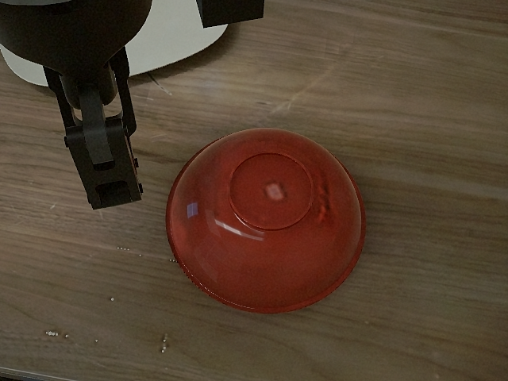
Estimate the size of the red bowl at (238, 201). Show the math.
Physical size ≈ 16.5 cm
Opposite edges: (165, 220), (365, 220)
Size in the image = 365 - 165 = 200 px
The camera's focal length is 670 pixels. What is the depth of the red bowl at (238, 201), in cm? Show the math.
Depth = focal length · physical size / size in the image = 670 · 16.5 / 200 = 55.3 cm
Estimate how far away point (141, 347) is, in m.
0.509
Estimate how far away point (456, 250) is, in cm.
55.6
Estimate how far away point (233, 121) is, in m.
0.600
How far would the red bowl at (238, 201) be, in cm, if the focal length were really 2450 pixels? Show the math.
Depth = focal length · physical size / size in the image = 2450 · 16.5 / 200 = 202.1 cm
